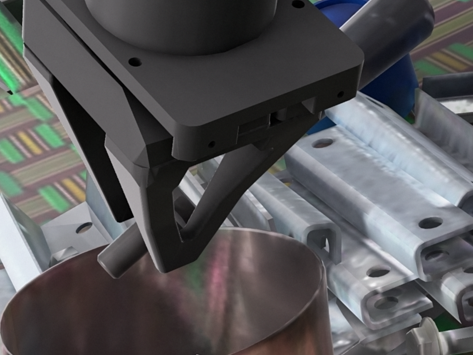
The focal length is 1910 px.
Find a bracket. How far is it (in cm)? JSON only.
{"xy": [391, 216], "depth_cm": 82.5}
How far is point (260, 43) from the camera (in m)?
0.55
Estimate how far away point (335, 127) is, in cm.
92.5
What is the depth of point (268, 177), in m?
0.90
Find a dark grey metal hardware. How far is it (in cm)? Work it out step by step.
Pixel: (122, 249)
Opposite edges: (114, 239), (136, 262)
Size in pixels = √((136 - 114)² + (262 - 239)²) = 32 px
Physical size ≈ 1.0 cm
Distance from the camera = focal length · physical size / size in pixels = 1910 · 1.0 / 32 = 59.7 cm
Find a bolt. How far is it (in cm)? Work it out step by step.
Pixel: (424, 351)
Opposite edges: (405, 340), (463, 352)
Size in pixels = √((463 - 405)² + (352 - 340)²) = 59 px
Physical size ≈ 2.5 cm
Distance from the camera = focal length · physical size / size in pixels = 1910 · 2.5 / 59 = 80.9 cm
